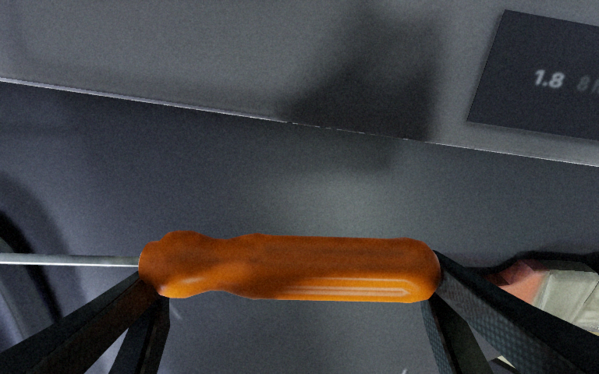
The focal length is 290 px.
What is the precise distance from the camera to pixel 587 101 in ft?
0.351

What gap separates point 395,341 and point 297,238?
0.141 meters

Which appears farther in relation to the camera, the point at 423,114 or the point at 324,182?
the point at 324,182

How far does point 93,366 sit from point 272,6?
219mm

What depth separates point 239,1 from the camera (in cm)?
9.2

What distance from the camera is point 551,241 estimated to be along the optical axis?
0.537 feet

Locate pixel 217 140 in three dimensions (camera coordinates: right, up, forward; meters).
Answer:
(-0.037, 0.021, 0.133)

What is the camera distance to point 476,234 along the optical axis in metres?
0.159

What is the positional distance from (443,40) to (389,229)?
9.1 cm

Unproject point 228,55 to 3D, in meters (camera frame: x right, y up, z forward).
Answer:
(-0.024, 0.043, 0.097)

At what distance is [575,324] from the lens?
0.172 meters

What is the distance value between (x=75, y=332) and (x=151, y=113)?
92mm

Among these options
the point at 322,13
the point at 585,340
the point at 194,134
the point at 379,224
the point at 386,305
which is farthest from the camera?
the point at 386,305

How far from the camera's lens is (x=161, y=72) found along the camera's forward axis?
0.098 metres

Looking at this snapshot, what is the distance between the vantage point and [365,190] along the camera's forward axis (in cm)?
14.6

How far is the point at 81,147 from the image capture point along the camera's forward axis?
13.0 centimetres

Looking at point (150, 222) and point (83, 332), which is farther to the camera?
point (150, 222)

